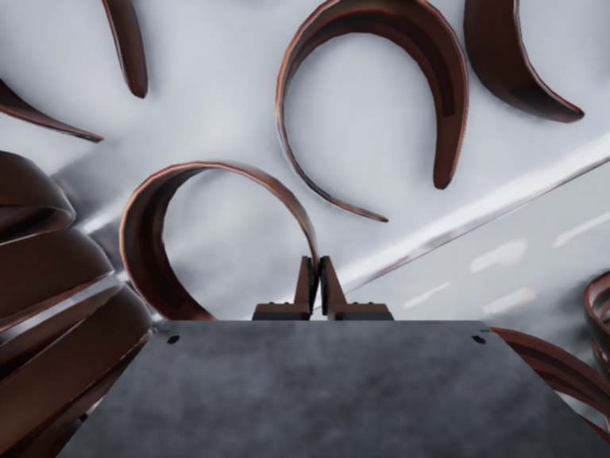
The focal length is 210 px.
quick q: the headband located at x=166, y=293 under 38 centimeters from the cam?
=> yes
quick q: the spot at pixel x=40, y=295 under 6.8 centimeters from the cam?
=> no
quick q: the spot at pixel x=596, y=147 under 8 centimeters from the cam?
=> no
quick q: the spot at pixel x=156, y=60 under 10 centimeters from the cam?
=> no
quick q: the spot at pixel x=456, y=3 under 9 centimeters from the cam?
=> no
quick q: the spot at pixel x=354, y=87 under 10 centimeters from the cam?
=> no
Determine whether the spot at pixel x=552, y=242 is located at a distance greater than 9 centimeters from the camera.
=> yes
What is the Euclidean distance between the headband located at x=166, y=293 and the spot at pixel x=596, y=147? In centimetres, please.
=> 39.0
